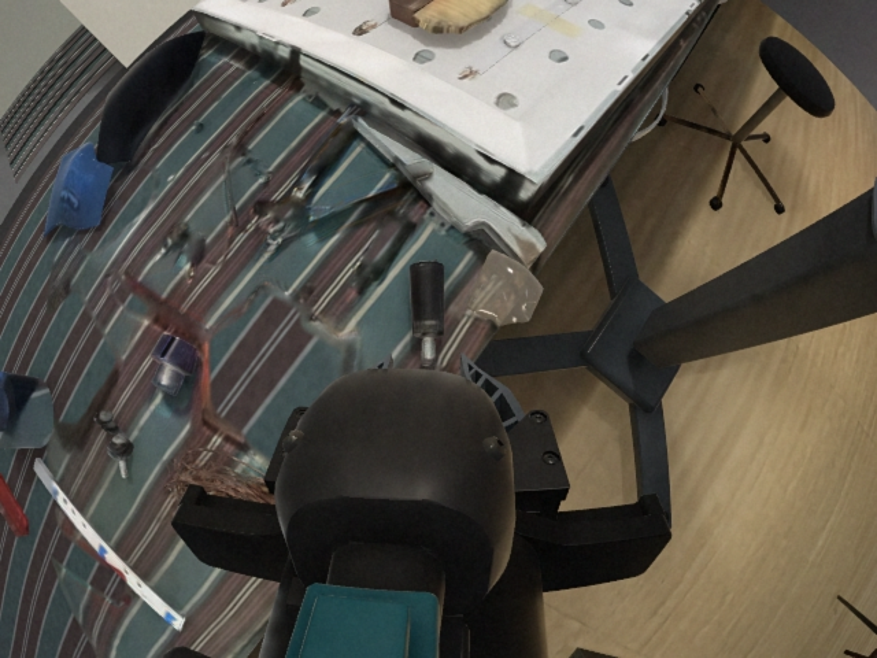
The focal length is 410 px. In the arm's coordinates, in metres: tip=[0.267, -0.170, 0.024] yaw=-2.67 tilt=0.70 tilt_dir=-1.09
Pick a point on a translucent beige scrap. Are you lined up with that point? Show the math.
Translucent beige scrap: pixel (492, 298)
Spot straight below the gripper: (429, 376)
Gap right in the picture ≈ 0.037 m
Gap up in the picture ≈ 0.044 m
Picture right, in the arm's axes = (cos(yaw), sin(yaw)) = (cos(-2.67), sin(-2.67)) = (-0.891, -0.454)
Picture up, in the arm's axes = (-sin(yaw), cos(yaw)) = (0.454, -0.891)
Move = gap right · picture right + gap up · picture up = 0.037 · (-0.891, -0.454) + 0.044 · (0.454, -0.891) = (-0.013, -0.056) m
New position = tip + move = (0.267, -0.170) + (-0.013, -0.056) = (0.254, -0.226) m
Length of the move = √((-0.013)² + (-0.056)²) = 0.057 m
Lined up (within 0.02 m)? 0.057 ≥ 0.02, so no
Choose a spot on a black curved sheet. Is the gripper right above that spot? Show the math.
Black curved sheet: pixel (174, 61)
Spot straight below the gripper: (429, 376)
Gap right in the picture ≈ -0.241 m
Gap up in the picture ≈ 0.274 m
Picture right, in the arm's axes = (cos(yaw), sin(yaw)) = (cos(-2.67), sin(-2.67)) = (-0.891, -0.454)
Picture up, in the arm's axes = (-sin(yaw), cos(yaw)) = (0.454, -0.891)
Move = gap right · picture right + gap up · picture up = -0.241 · (-0.891, -0.454) + 0.274 · (0.454, -0.891) = (0.339, -0.135) m
New position = tip + move = (0.267, -0.170) + (0.339, -0.135) = (0.606, -0.305) m
Length of the move = √(0.339² + (-0.135)²) = 0.365 m
Lined up (within 0.02 m)? 0.365 ≥ 0.02, so no
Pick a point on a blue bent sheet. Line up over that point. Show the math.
Blue bent sheet: pixel (66, 202)
Spot straight below the gripper: (429, 376)
Gap right in the picture ≈ -0.340 m
Gap up in the picture ≈ 0.143 m
Picture right, in the arm's axes = (cos(yaw), sin(yaw)) = (cos(-2.67), sin(-2.67)) = (-0.891, -0.454)
Picture up, in the arm's axes = (-sin(yaw), cos(yaw)) = (0.454, -0.891)
Move = gap right · picture right + gap up · picture up = -0.340 · (-0.891, -0.454) + 0.143 · (0.454, -0.891) = (0.368, 0.027) m
New position = tip + move = (0.267, -0.170) + (0.368, 0.027) = (0.635, -0.143) m
Length of the move = √(0.368² + 0.027²) = 0.369 m
Lined up before moving (within 0.02 m)? 0.369 ≥ 0.02, so no
